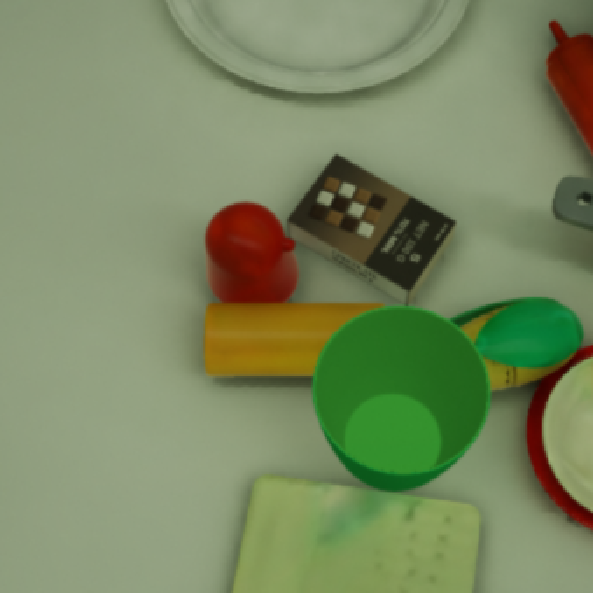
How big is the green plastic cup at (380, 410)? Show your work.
Real size ≈ 7.9 cm
Edges: (336, 456), (461, 330)
Apparent size = √((461 − 336)² + (456 − 330)²) = 177 px
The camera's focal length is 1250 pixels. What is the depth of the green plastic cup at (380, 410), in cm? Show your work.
Distance = focal length × real size / apparent size = 1250 × 7.9 / 177 = 55.8 cm
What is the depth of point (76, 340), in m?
0.628
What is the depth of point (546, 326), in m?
0.594
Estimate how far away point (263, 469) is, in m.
0.602
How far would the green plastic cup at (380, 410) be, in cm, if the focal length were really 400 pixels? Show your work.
Distance = focal length × real size / apparent size = 400 × 7.9 / 177 = 17.9 cm
